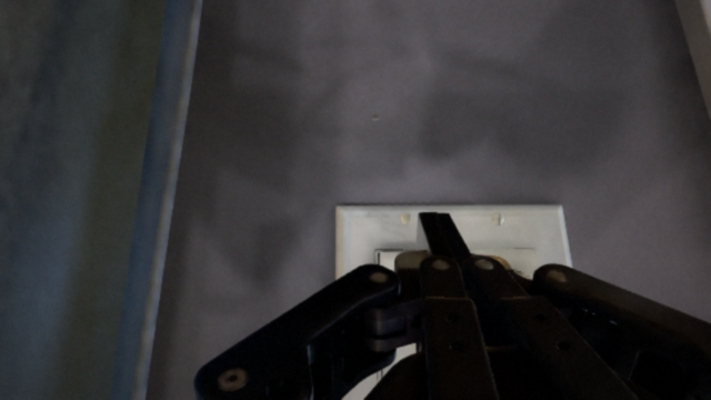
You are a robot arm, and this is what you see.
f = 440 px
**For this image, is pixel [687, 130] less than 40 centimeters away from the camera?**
yes

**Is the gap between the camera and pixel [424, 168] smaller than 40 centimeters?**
yes

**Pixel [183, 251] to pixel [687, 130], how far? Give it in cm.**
27.5 centimeters

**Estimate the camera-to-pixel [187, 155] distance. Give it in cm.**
23.1 centimeters

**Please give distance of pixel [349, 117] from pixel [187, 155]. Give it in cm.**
8.8 centimeters

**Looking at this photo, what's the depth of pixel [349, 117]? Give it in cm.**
24.0 centimeters

